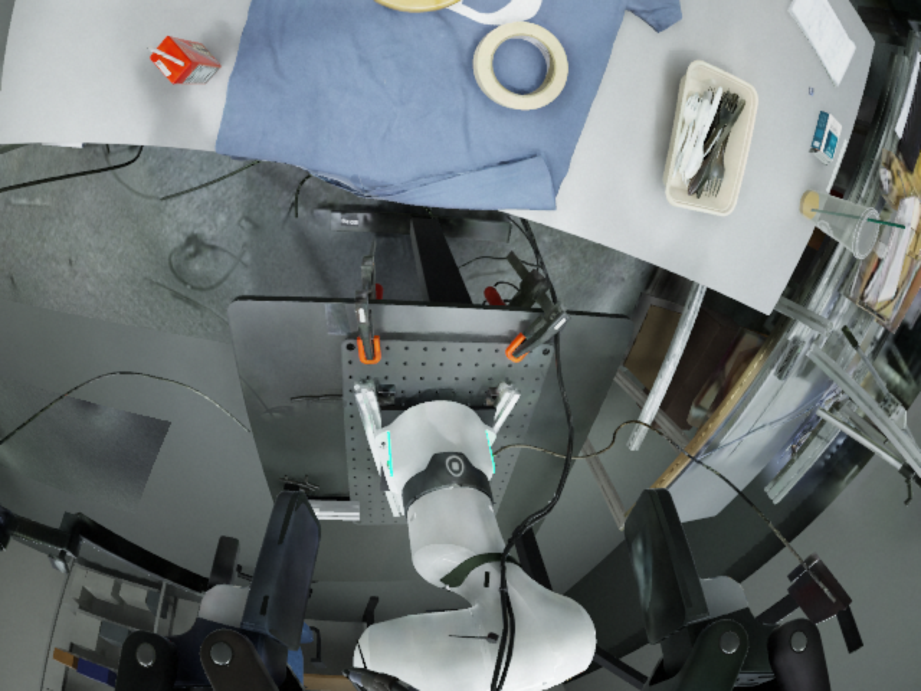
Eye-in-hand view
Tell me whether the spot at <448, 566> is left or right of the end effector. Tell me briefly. The spot at <448, 566>? left.
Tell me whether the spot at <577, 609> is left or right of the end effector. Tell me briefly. The spot at <577, 609>? right.
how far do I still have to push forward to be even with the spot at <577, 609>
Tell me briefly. The spot at <577, 609>: 2.1 in.
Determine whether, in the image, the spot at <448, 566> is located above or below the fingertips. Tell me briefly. In the image, the spot at <448, 566> is below the fingertips.
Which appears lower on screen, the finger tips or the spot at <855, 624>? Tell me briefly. The spot at <855, 624> is lower in the picture.
